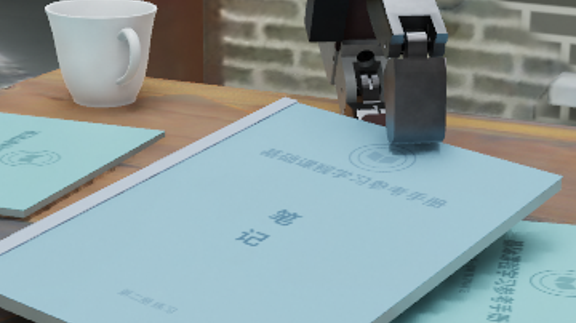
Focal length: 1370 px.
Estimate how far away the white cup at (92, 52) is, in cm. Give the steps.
True size ≈ 7.3 cm
Edges: (57, 52), (148, 52)
Apparent size = 148 − 57 = 91 px
Depth = focal length × true size ÷ apparent size = 1370 × 7.3 ÷ 91 = 109.9 cm
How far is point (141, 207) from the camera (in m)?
0.785
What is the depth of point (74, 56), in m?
1.104
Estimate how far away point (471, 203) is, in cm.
79.3
